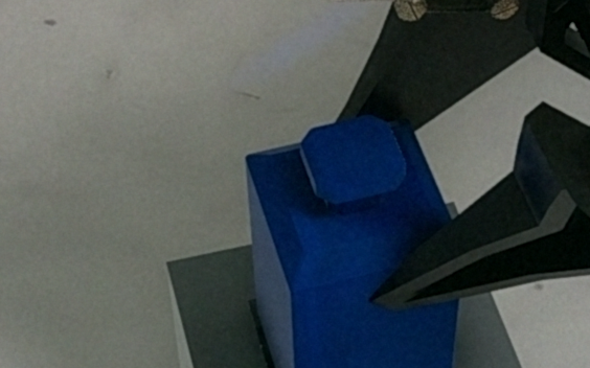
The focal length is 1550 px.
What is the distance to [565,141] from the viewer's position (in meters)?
0.324

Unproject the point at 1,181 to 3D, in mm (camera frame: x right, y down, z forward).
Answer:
(-112, -1, 591)

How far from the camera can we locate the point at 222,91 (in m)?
0.619

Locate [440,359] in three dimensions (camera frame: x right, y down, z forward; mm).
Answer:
(39, 47, 416)

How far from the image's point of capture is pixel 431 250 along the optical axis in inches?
14.52

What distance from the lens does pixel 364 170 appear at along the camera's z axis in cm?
37.3

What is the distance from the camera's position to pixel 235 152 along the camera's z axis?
23.57 inches

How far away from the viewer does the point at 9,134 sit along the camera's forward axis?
0.606 meters

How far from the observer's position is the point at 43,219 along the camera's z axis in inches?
22.80

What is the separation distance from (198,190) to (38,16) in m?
0.118

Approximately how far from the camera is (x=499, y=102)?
2.011ft

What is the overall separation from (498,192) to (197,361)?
0.412ft

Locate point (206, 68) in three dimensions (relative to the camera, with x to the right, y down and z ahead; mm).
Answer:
(-36, -47, 628)

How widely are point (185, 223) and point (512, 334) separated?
5.02 inches

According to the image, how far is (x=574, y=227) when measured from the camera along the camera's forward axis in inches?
14.58
